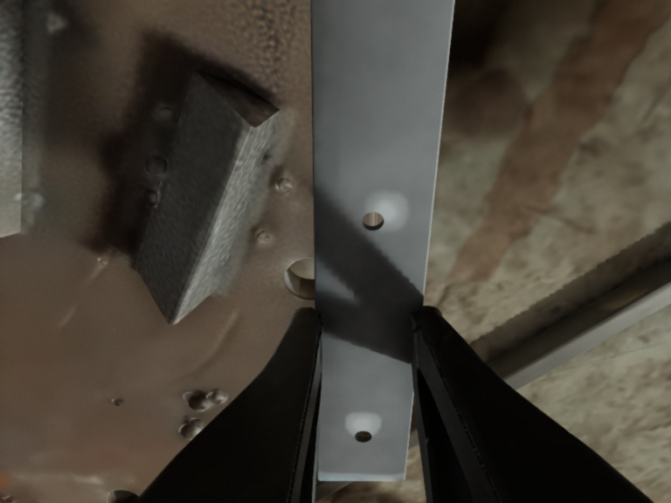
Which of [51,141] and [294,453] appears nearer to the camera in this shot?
[294,453]

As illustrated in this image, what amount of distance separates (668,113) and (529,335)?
12.5cm

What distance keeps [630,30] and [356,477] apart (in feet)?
0.634

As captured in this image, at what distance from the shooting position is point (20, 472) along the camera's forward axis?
0.280m

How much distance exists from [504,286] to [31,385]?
8.23 inches

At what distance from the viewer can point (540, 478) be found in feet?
0.275

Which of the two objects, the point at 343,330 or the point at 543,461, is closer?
the point at 543,461

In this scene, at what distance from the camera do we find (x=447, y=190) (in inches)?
11.59

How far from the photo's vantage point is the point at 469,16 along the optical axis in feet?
0.826

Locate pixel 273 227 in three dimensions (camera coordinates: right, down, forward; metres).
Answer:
(-0.019, -0.007, 0.211)

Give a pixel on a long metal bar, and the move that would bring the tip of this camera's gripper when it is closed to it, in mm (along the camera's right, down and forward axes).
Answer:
(588,324), offset (113, 18, 173)

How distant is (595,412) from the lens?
375 millimetres

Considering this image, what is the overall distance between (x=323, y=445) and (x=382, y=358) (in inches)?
1.28

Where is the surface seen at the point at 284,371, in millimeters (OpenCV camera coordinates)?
(-9, 20, 113)

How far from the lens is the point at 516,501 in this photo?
0.079 metres

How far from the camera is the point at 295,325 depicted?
0.438ft

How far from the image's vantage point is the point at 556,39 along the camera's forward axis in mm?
257

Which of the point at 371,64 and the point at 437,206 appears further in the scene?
the point at 437,206
